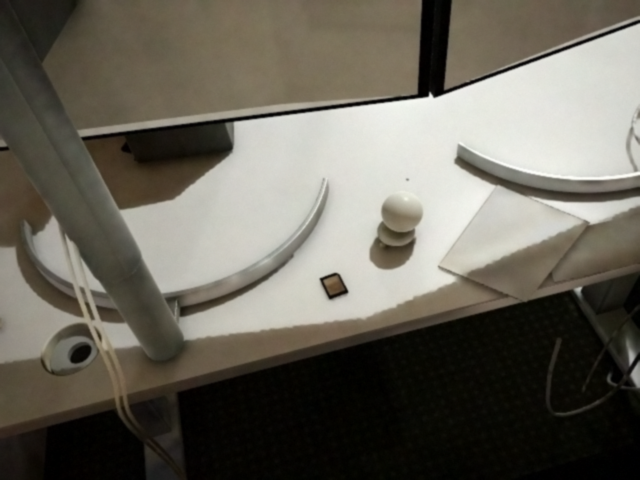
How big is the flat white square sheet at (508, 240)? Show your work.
Actual span ~ 11.3 cm
Opposite edges: (475, 215), (550, 271)
Span in the image = sqrt((550 - 475)**2 + (271 - 215)**2) = 94 px
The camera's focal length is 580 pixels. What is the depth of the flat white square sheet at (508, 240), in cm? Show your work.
Distance = focal length * actual span / span in the image = 580 * 11.3 / 94 = 69.7 cm
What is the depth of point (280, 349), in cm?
62.2
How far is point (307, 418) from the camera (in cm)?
140.3
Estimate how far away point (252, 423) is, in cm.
140.9
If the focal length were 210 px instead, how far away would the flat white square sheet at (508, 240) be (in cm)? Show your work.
Distance = focal length * actual span / span in the image = 210 * 11.3 / 94 = 25.2 cm
